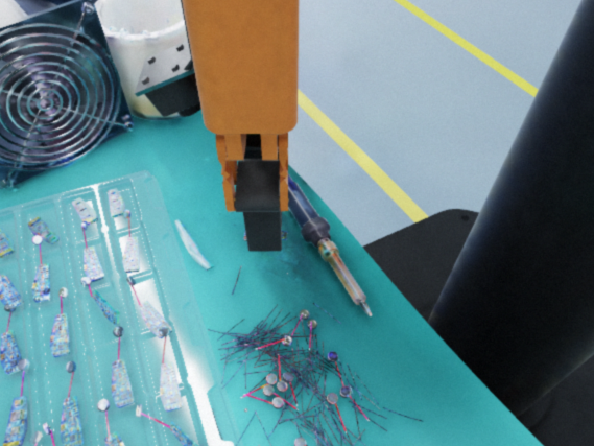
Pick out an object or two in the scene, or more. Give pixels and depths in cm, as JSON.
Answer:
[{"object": "dark fume extractor fan", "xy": [76, 85], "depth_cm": 38.2}, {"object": "dark soldering iron", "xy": [300, 209], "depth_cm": 35.2}]

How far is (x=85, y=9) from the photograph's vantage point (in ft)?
1.106

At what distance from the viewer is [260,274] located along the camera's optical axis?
1.113 feet

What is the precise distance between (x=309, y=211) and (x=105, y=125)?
0.627ft

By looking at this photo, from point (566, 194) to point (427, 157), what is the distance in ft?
3.897

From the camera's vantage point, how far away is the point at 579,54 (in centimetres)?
28.5

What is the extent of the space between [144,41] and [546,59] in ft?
5.900

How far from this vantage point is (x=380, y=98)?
164.2 cm

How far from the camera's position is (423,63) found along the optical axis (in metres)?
1.766

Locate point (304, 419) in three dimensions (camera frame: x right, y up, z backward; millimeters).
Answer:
(4, -111, -278)

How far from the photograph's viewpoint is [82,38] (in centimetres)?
37.1

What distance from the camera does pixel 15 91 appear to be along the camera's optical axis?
347mm

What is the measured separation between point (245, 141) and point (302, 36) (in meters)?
1.764

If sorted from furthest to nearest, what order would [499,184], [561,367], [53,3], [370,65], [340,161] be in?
1. [370,65]
2. [340,161]
3. [561,367]
4. [499,184]
5. [53,3]

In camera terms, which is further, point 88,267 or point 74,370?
point 88,267

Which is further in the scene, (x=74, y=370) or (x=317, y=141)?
(x=317, y=141)

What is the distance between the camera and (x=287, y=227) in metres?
0.365

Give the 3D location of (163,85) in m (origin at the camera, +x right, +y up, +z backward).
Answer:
(-0.059, 0.061, -0.220)
